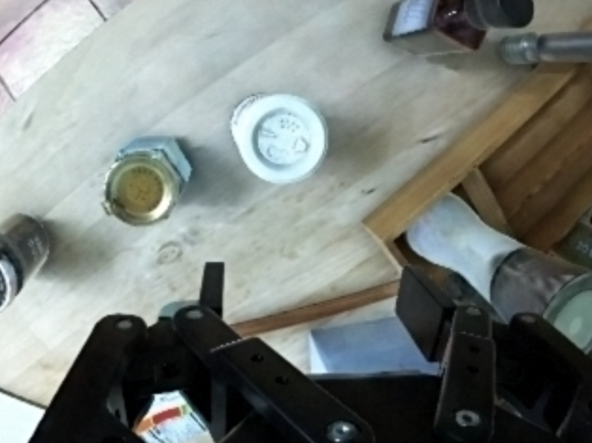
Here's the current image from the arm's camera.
| point (568, 4) alignment move from the gripper's centerline | Right: 12.1 in and up: 7.6 in |
| the dark small bottle at (447, 29) alignment move from the gripper's centerline | Right: 4.1 in and up: 4.7 in |
| fingertips nearer point (411, 0) or point (564, 140) | Point (411, 0) |
| the small jar at (31, 249) forward distance from tips along the gripper's axis | 5.6 in |
